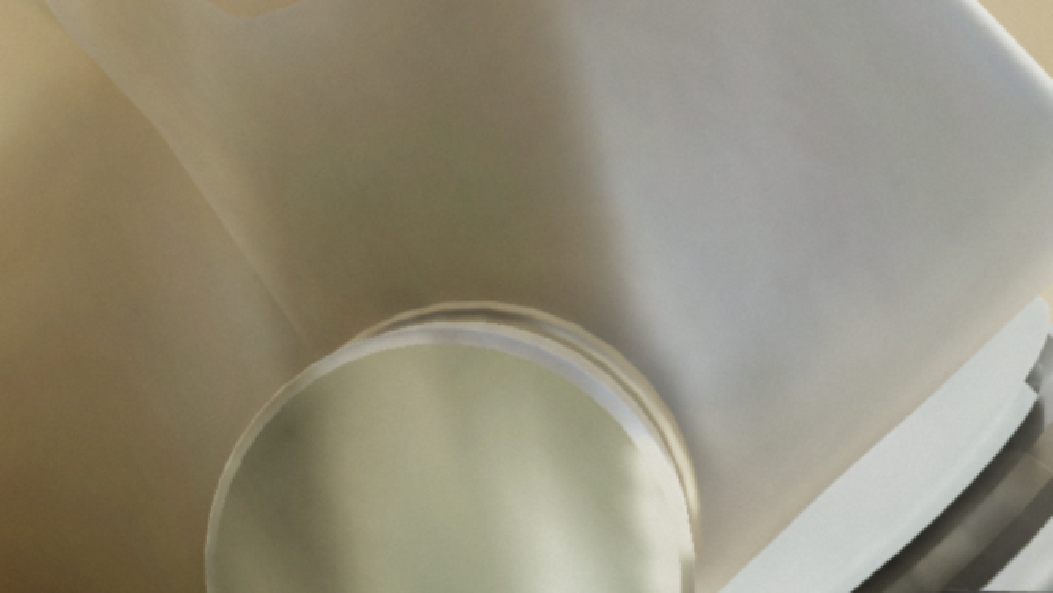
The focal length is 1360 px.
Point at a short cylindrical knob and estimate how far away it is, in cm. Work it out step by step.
Location: (561, 513)
Edge pixels: (208, 523), (701, 523)
Apparent size = 701 - 208 = 493 px
Real size ≈ 4.9 cm
Distance from the camera = focal length · real size / apparent size = 1360 · 4.9 / 493 = 13.5 cm
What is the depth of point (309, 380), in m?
0.135
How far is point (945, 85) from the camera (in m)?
0.155
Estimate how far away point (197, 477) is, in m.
0.166
